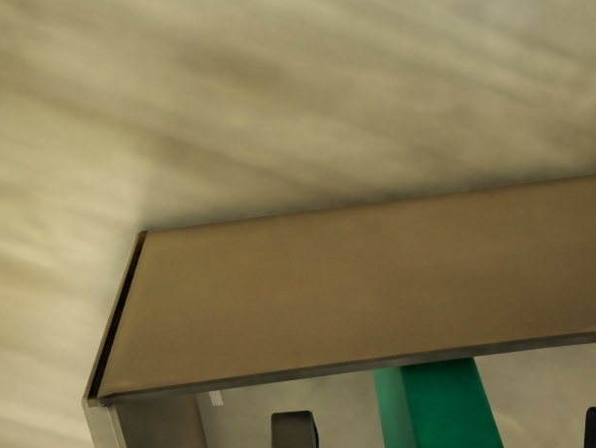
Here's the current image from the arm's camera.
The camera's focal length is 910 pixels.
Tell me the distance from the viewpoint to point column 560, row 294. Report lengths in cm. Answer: Point column 560, row 294 sits about 17.6 cm away.
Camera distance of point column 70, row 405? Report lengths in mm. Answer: It's 255 mm away.
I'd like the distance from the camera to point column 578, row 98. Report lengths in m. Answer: Roughly 0.217 m from the viewpoint.
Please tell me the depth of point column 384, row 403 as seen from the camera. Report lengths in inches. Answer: Roughly 7.7 in from the viewpoint.
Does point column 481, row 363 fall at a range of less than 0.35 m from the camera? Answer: Yep
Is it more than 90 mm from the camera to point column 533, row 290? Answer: Yep
